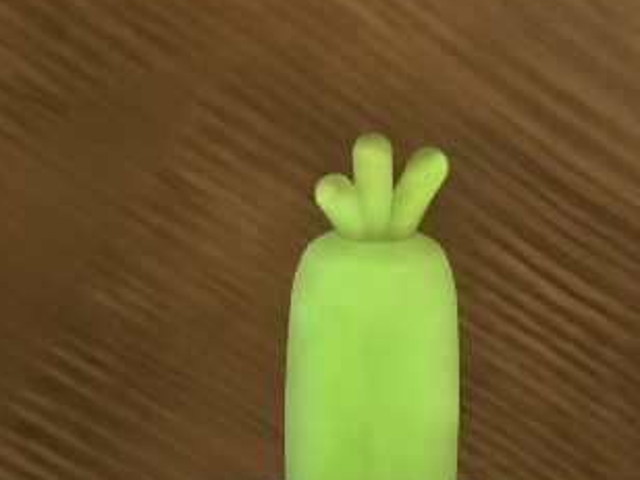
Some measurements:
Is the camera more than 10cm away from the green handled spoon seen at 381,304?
Yes
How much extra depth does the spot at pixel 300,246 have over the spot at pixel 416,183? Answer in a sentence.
My estimate is 7.4cm.
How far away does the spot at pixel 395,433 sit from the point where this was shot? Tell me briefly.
Around 15.2cm.
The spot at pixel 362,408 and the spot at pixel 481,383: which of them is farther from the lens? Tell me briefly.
The spot at pixel 481,383, I'd say.
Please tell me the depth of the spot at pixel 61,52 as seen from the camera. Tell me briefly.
Around 21.6cm.
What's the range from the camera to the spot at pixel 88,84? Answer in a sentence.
The depth is 21.7cm.
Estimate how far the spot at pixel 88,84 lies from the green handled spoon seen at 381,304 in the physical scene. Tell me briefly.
Straight line: 8.9cm.
